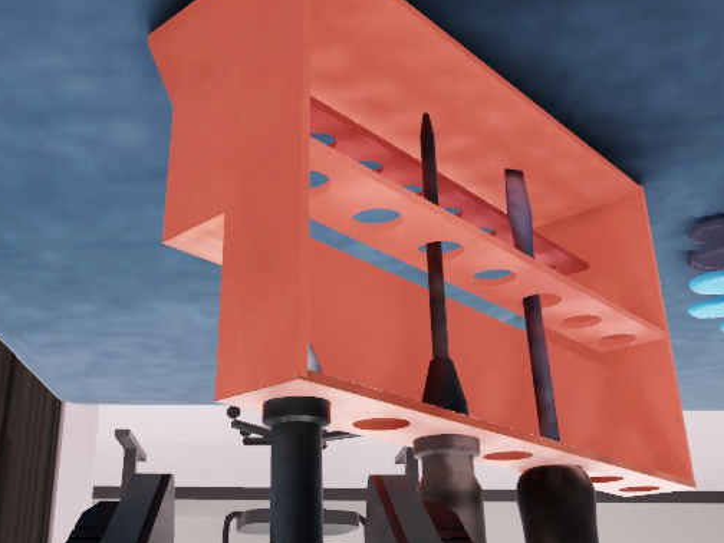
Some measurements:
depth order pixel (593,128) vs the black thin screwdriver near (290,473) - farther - pixel (593,128)
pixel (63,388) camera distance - 55.9 cm
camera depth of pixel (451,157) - 28.6 cm
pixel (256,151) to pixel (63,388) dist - 43.1 cm
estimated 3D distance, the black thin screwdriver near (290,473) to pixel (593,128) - 17.1 cm
